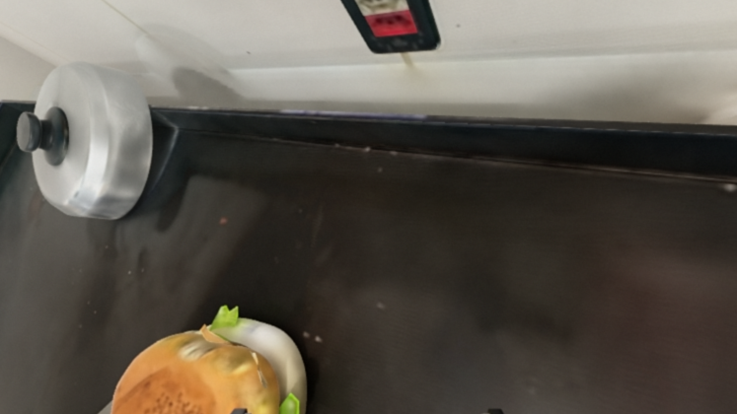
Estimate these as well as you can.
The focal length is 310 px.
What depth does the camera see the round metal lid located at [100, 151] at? 31.9 centimeters
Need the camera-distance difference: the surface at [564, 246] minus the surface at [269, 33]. -17.9 centimeters
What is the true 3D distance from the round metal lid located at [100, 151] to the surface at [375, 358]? 32.6 centimeters
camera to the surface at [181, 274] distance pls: 30.8 centimeters
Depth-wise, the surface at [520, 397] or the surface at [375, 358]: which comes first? the surface at [520, 397]
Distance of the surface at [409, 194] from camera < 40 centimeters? yes
